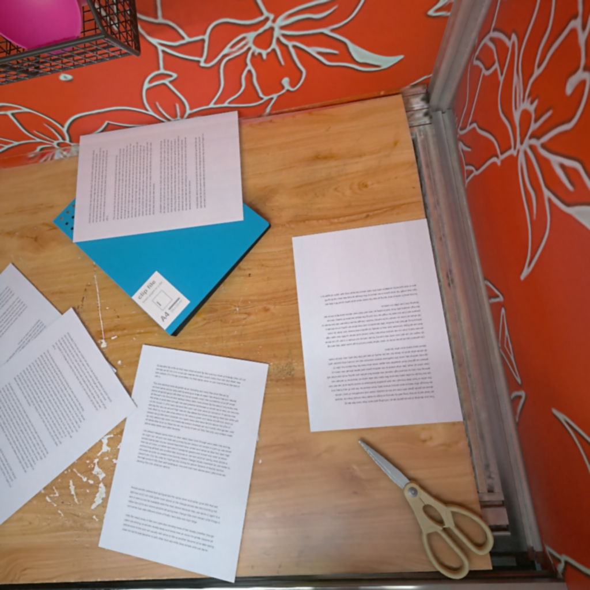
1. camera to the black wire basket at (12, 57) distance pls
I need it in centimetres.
29.8 centimetres
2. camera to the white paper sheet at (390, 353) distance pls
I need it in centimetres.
51.2 centimetres
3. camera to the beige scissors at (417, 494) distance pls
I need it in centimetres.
46.5 centimetres
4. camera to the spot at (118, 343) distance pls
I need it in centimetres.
57.9 centimetres
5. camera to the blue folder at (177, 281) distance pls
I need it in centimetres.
56.3 centimetres
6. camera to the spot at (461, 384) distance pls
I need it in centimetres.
51.5 centimetres
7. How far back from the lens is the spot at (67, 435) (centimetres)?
55.6 centimetres
